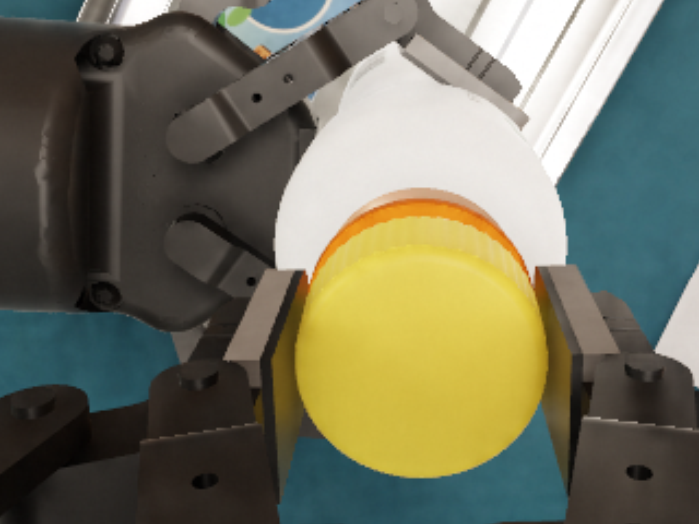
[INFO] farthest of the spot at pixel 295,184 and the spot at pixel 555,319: the spot at pixel 295,184
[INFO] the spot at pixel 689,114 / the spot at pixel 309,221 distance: 0.231 meters
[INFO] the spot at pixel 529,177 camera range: 0.180 meters
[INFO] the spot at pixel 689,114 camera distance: 0.352 meters
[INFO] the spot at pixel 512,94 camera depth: 0.226 meters
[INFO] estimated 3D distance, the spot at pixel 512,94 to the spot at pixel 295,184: 0.070 meters
